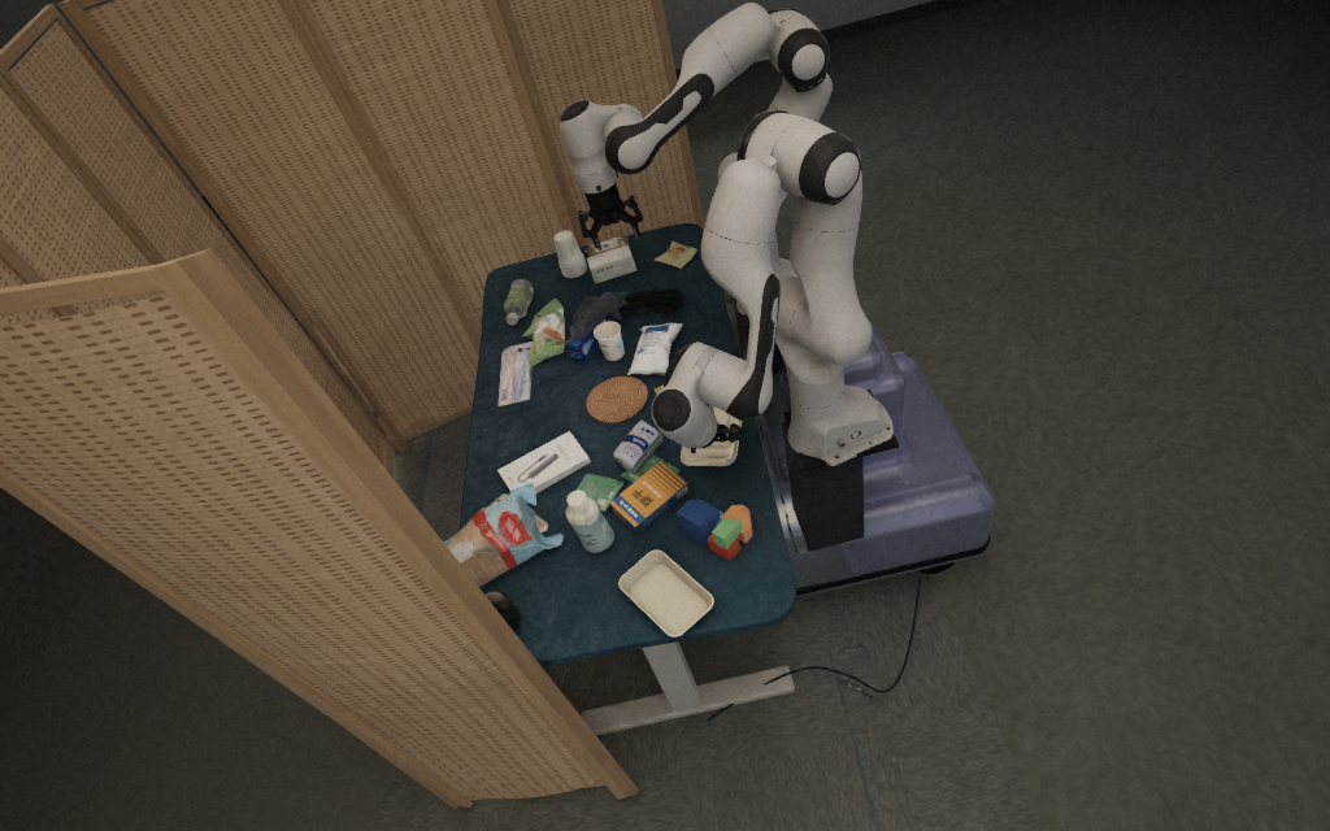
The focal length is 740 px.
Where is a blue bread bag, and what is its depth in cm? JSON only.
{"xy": [495, 543], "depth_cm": 149.6}
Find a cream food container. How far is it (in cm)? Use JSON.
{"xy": [651, 588], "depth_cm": 145.5}
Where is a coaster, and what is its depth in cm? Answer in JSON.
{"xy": [627, 396], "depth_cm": 183.9}
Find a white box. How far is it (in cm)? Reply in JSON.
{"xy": [564, 462], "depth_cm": 171.3}
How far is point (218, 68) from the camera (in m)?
1.994
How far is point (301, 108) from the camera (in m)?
2.136
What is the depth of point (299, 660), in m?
1.339
